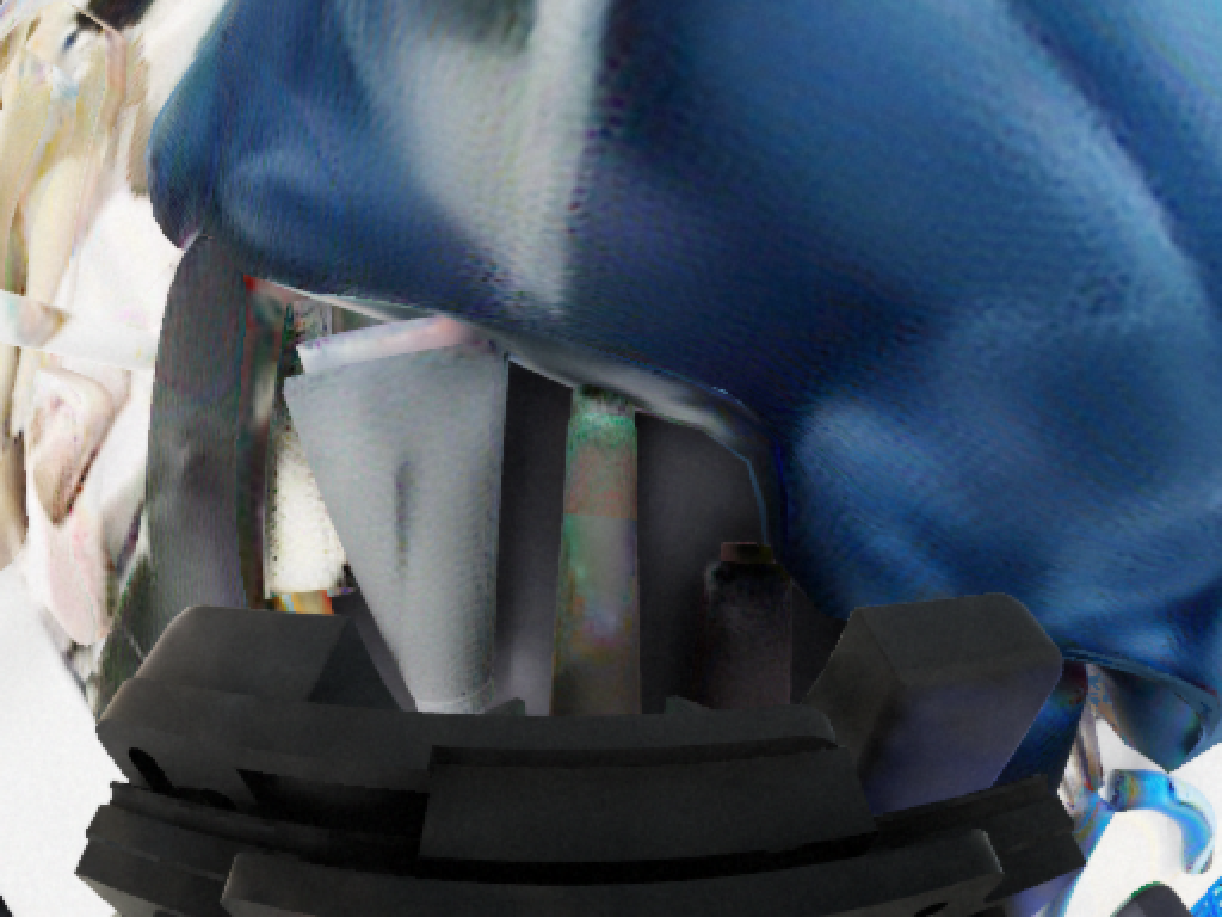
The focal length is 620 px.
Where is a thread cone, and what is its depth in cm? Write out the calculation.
Location: (605, 581)
Edge pixels: (561, 550), (637, 550)
Apparent size = 637 - 561 = 76 px
Physical size ≈ 2.0 cm
Depth = focal length * physical size / apparent size = 620 * 2.0 / 76 = 16.3 cm
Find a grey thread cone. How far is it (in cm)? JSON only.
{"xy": [421, 409], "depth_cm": 13.9}
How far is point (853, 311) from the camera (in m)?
0.102
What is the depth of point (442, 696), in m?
0.161
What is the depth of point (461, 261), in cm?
12.1
